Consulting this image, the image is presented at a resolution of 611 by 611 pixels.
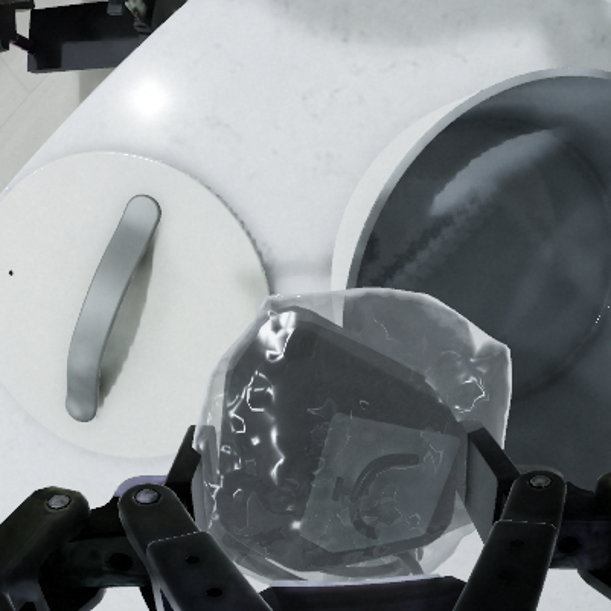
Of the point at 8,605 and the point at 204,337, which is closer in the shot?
the point at 8,605

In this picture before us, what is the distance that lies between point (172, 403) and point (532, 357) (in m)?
0.23

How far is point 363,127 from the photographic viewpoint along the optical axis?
0.29 metres

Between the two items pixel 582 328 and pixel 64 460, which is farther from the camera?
pixel 64 460

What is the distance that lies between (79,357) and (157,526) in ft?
0.73

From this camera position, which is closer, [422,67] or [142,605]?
[422,67]

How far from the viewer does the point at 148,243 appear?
0.971 feet

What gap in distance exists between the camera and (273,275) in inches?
12.48

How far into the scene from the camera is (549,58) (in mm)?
285

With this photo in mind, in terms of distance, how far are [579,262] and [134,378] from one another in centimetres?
28.7

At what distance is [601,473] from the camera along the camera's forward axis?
23.6 cm

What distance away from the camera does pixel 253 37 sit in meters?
0.28

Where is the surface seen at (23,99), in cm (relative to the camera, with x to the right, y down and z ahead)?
(-72.5, -49.3, 115.5)

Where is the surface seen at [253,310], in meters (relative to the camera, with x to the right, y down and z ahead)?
(-0.030, 0.003, 0.315)

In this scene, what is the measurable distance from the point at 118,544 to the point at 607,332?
1.017ft

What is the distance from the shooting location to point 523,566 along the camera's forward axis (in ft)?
0.25

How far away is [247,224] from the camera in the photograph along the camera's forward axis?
309 mm

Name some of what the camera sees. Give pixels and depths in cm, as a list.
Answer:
- white lid (142, 308): 31.4 cm
